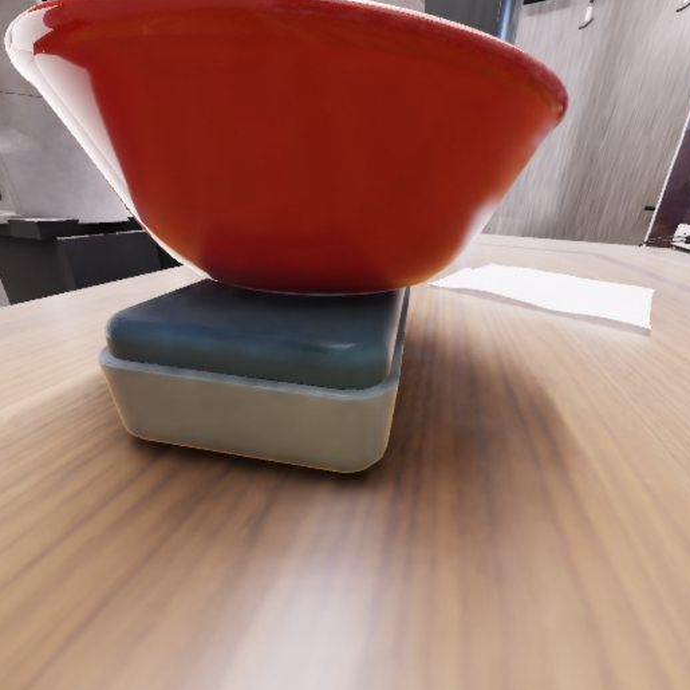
The range from the camera to the white sheet located at column 539, row 286 is 28cm.
The camera sees pixel column 370, row 558 at a depth of 7cm.
The range from the camera to the red bowl located at column 256, row 121 is 6cm.
The photo places the small square box located at column 232, row 399 at a depth of 8cm.
